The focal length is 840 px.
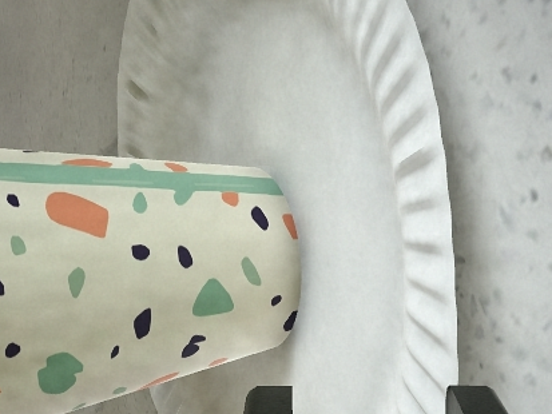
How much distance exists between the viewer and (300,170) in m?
0.24

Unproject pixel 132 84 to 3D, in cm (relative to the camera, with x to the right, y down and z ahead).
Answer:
(-5.7, -4.8, 33.2)

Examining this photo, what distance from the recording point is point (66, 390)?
21.7cm

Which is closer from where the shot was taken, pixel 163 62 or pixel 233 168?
pixel 233 168

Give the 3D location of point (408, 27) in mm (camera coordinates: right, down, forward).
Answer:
(27, -37, 170)

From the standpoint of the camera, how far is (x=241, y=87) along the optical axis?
0.27 meters

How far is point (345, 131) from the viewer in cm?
22.0

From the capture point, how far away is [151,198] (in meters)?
0.23

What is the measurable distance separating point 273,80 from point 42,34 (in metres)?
0.31

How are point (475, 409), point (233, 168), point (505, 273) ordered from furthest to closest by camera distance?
1. point (233, 168)
2. point (505, 273)
3. point (475, 409)

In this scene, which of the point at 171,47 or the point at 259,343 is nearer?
the point at 259,343

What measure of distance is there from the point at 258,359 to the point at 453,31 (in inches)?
5.47

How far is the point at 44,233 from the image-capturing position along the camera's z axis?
8.17 inches

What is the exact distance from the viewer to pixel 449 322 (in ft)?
0.52

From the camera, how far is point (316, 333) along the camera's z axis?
24.2cm

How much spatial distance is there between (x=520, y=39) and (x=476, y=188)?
0.108 ft

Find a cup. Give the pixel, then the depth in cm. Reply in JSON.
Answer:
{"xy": [165, 293], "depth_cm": 22.2}

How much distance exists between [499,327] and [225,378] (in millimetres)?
149
